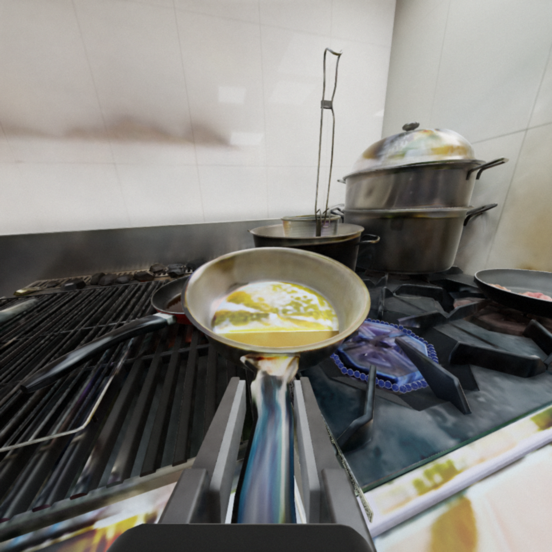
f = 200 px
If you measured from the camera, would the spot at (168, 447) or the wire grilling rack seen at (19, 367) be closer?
The spot at (168, 447) and the wire grilling rack seen at (19, 367) differ in depth, and the closer of them is the spot at (168, 447).
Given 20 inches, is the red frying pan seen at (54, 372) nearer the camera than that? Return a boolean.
true
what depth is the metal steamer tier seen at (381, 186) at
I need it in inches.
The distance between the lens and the metal steamer tier seen at (381, 186) is 19.7 inches.
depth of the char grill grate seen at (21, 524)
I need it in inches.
Looking through the camera, the char grill grate seen at (21, 524) is about 5.9 inches away.
